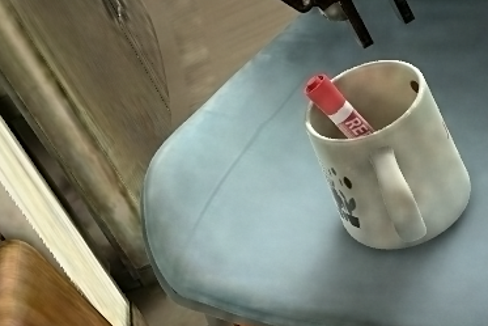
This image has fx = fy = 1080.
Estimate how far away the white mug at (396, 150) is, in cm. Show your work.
True size ≈ 9.0 cm
Endpoints: (327, 182), (447, 128)
Size in the image = √((447 - 327)² + (182 - 128)²) = 132 px
Distance from the camera = focal length · true size / size in the image = 1080 · 9.0 / 132 = 73.6 cm
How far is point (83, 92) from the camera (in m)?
1.661
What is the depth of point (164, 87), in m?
2.179
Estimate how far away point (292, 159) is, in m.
0.893
